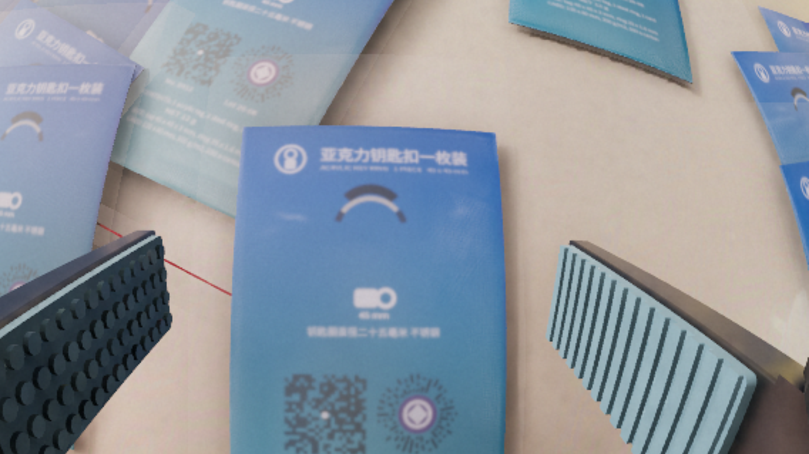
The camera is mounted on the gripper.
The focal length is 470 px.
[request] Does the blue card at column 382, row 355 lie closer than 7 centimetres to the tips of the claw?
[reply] yes
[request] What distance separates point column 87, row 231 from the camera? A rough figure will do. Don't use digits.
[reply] fourteen centimetres
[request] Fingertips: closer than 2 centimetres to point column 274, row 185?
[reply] no
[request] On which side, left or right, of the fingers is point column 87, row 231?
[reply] left
